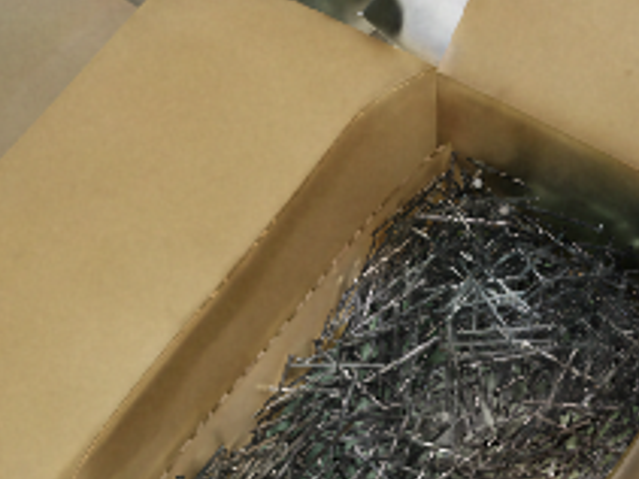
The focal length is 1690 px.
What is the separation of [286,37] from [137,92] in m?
0.12

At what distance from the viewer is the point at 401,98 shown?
124.3cm

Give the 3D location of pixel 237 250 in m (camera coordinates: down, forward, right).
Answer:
(0.007, 1.156, -0.056)

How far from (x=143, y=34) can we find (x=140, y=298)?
258 mm

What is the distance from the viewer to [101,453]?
3.603 ft

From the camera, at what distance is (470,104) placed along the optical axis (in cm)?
124.1

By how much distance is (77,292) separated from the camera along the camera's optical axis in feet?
3.79

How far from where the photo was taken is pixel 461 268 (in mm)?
1274

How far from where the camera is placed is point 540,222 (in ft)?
4.22

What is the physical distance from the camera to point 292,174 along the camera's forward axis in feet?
3.90

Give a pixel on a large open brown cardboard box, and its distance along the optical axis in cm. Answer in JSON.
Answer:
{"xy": [240, 104], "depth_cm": 124.1}

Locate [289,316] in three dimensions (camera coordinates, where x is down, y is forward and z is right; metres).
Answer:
(0.057, 1.251, -0.023)

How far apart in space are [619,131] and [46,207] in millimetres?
406

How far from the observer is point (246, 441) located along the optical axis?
3.989 feet

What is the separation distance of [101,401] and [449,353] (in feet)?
0.90
